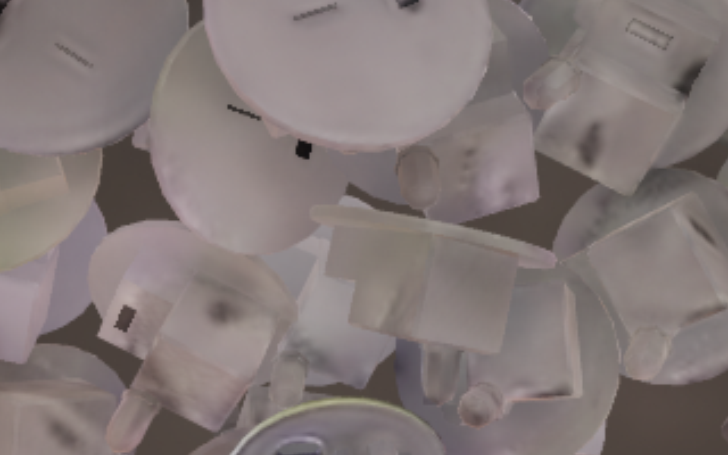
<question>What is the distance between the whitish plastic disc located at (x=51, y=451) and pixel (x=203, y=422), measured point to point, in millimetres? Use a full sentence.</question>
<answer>Pixel (x=203, y=422) lies at a distance from the whitish plastic disc located at (x=51, y=451) of about 22 millimetres.</answer>
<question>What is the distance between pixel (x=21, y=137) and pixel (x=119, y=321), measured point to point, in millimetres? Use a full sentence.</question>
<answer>Pixel (x=119, y=321) lies at a distance from pixel (x=21, y=137) of about 29 millimetres.</answer>
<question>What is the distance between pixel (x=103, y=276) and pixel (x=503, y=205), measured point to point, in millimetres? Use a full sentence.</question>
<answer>Pixel (x=503, y=205) lies at a distance from pixel (x=103, y=276) of about 59 millimetres.</answer>
